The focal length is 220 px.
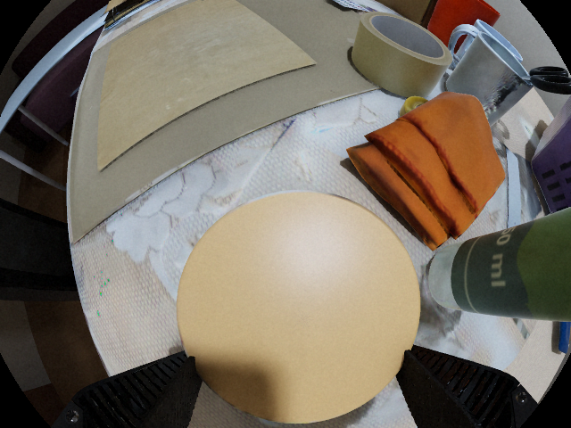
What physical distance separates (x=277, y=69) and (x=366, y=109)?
8.8 cm

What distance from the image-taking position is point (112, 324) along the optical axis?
12.0 cm

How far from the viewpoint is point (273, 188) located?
0.145 meters

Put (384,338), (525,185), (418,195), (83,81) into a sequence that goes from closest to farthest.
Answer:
1. (384,338)
2. (418,195)
3. (525,185)
4. (83,81)

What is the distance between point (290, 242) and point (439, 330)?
0.463ft

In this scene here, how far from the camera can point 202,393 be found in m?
0.108

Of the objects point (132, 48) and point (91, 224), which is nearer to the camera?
point (91, 224)

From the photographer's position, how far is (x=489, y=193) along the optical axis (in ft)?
0.376

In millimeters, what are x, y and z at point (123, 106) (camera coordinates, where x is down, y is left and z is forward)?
(-114, 172, 167)

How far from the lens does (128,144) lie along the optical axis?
0.153 m

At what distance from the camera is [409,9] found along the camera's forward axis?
205 mm

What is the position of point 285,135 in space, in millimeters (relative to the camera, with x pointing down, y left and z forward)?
(-59, 0, 156)

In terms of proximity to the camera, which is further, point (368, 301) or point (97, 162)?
point (97, 162)

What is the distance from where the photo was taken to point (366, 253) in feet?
0.241

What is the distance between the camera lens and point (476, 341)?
11.0 centimetres

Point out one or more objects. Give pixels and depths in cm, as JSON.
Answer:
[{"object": "long flat strip", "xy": [509, 156], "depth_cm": 15.3}, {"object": "orange folded cloth", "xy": [417, 156], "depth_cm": 11.8}, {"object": "grey brown sheet", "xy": [334, 50], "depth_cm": 18.3}, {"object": "light tan board", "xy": [149, 56], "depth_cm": 19.1}, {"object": "thick light orange disc", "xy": [272, 304], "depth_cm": 6.9}]

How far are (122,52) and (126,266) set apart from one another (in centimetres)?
32.8

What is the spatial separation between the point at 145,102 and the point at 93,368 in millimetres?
1535
